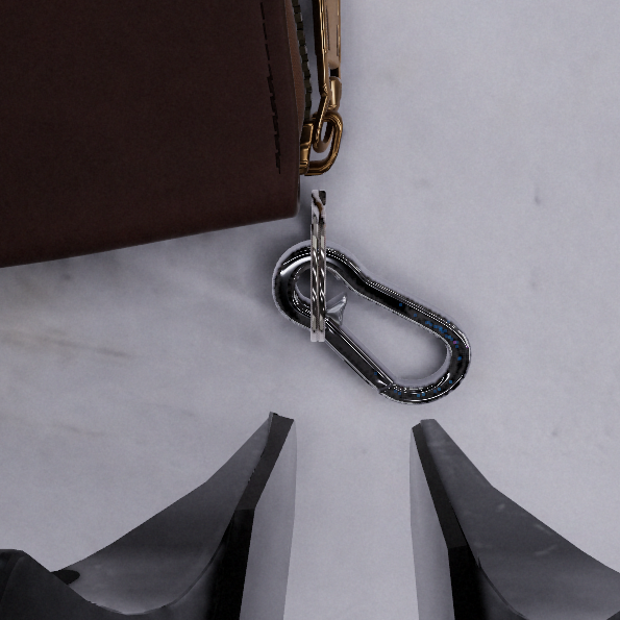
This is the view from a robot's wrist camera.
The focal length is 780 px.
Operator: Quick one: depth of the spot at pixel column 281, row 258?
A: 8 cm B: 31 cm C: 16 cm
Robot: C
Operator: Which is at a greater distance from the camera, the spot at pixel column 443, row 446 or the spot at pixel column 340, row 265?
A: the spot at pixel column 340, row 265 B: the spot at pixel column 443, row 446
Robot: A
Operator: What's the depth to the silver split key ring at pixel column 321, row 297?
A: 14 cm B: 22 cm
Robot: A
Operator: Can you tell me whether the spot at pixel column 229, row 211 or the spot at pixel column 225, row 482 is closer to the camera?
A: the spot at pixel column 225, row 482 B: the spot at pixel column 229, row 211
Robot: A
